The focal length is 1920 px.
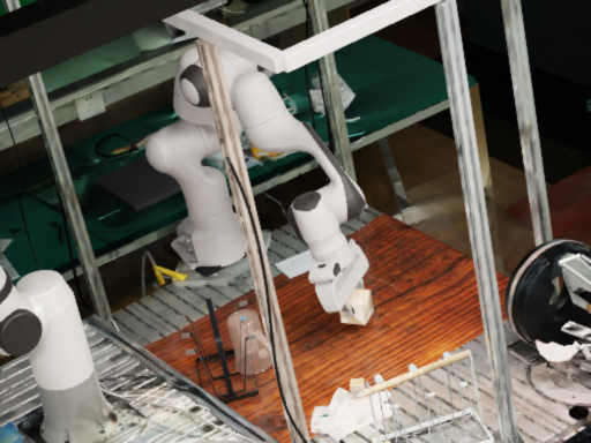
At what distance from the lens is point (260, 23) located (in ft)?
18.907

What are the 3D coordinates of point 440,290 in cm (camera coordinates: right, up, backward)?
(34.7, -16.5, -458.8)

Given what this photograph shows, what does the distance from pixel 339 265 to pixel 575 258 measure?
56.2 cm

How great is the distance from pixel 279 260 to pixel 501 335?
42.20 inches

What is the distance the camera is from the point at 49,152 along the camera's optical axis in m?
4.462

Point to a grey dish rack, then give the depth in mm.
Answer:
[446, 361], 3977 mm

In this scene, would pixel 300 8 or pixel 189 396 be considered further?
pixel 300 8

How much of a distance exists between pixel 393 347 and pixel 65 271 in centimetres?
106.1

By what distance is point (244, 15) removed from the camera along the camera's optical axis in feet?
17.917

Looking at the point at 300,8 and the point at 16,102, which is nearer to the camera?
the point at 16,102

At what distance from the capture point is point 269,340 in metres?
3.873

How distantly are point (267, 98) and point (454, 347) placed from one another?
709mm

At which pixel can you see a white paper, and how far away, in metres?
(326, 418), 4.211 metres

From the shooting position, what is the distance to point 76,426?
4.130m

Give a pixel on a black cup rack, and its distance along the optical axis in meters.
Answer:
[231,393], 4.322 meters

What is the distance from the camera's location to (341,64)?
5801 mm

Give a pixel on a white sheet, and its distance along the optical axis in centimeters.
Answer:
(299,263), 480.4 centimeters

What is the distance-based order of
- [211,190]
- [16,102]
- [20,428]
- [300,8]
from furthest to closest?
[300,8] → [16,102] → [211,190] → [20,428]

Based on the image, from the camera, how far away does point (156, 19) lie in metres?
2.591

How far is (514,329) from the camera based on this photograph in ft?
13.776

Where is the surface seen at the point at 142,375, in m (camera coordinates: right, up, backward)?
(-0.349, -0.351, -4.365)
